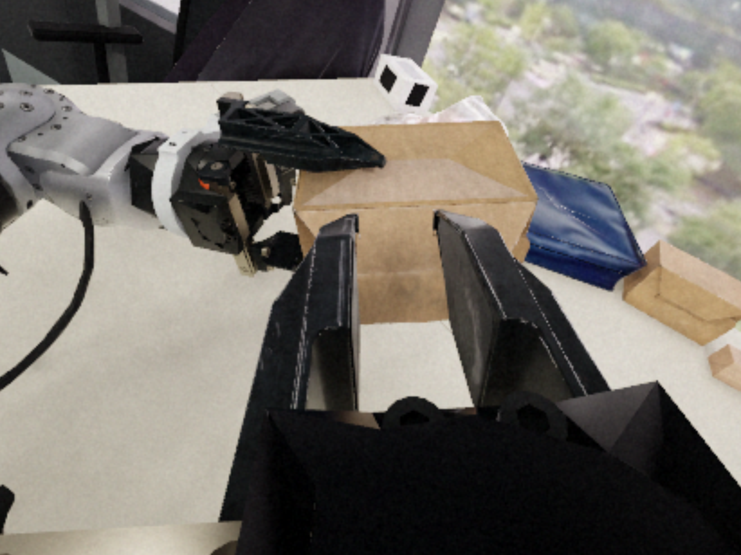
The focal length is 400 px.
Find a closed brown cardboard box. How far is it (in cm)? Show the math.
Location: (714, 301)
Opposite edges: (668, 327), (705, 263)
Apparent size = √((705 − 668)² + (327 − 263)²) = 74 px
Actual size ≈ 9.2 cm
Depth = focal length × actual size / apparent size = 400 × 9.2 / 74 = 49.7 cm
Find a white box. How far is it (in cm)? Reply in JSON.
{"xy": [410, 85], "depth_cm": 73.7}
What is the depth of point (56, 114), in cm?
23.2
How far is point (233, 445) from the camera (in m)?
0.266
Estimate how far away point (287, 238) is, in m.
0.257
